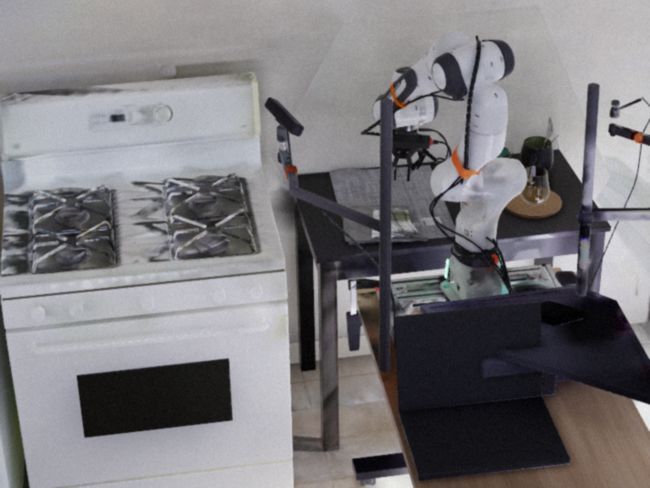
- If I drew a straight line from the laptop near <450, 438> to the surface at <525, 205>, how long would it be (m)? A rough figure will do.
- approx 1.1m
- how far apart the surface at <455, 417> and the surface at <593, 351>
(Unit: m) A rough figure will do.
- About 0.4m apart.
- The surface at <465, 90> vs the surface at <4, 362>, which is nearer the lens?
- Looks like the surface at <465, 90>.
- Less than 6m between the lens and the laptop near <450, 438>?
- Yep
